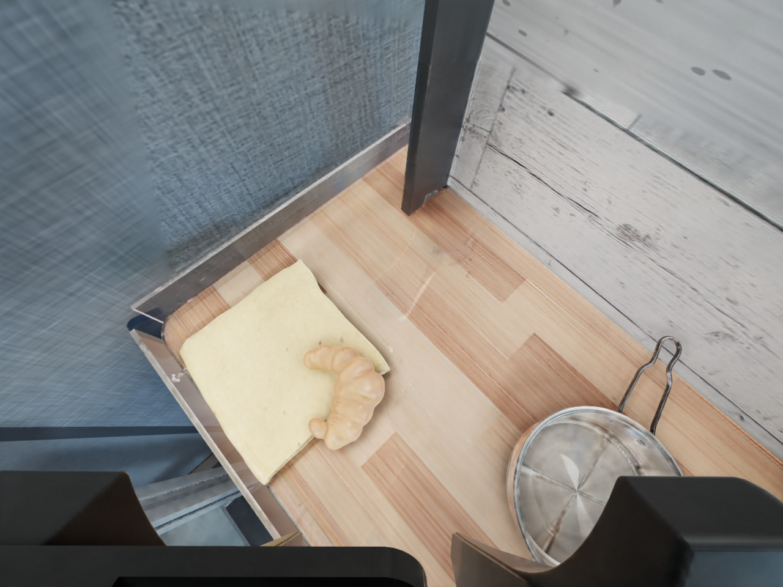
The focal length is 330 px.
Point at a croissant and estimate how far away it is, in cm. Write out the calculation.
Pixel: (359, 402)
Edge pixels: (342, 346), (349, 442)
Span in the image = sqrt((349 - 342)^2 + (442 - 346)^2) = 96 px
Physical span: about 5.7 cm
Depth = focal length * physical span / span in the image = 330 * 5.7 / 96 = 19.6 cm
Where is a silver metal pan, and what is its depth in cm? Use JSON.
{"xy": [553, 468], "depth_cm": 21.0}
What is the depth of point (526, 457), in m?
0.212
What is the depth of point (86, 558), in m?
0.033
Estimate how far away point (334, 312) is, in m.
0.235
